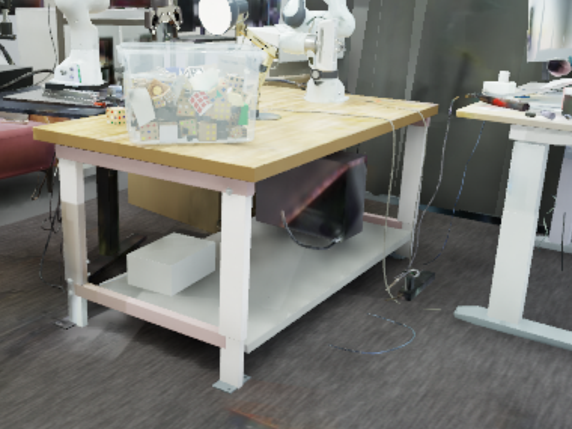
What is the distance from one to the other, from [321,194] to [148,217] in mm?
1213

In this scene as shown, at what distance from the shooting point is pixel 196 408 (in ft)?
6.880

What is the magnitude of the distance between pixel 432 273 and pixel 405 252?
0.284m

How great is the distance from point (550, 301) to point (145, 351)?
5.527 ft

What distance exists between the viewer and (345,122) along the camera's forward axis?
267.9 cm

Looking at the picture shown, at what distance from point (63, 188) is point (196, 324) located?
2.230 ft

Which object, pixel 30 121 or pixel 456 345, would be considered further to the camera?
pixel 30 121

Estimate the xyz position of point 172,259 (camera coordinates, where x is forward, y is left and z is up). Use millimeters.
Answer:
(2538, 412, -164)

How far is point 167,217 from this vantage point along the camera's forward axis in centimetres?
383.4

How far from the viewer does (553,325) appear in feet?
9.121

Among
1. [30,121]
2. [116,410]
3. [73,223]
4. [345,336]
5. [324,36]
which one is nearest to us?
[116,410]

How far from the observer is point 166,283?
8.249 feet

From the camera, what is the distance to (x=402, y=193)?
3.341 meters

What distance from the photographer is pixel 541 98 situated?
2.948 m

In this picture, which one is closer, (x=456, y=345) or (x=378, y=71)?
(x=456, y=345)

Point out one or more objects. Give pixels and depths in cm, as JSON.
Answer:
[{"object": "clear plastic storage box", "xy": [160, 109], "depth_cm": 214.7}]

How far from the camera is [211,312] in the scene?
2.421m

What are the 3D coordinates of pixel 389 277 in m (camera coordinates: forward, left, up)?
(3.162, -0.454, -0.280)
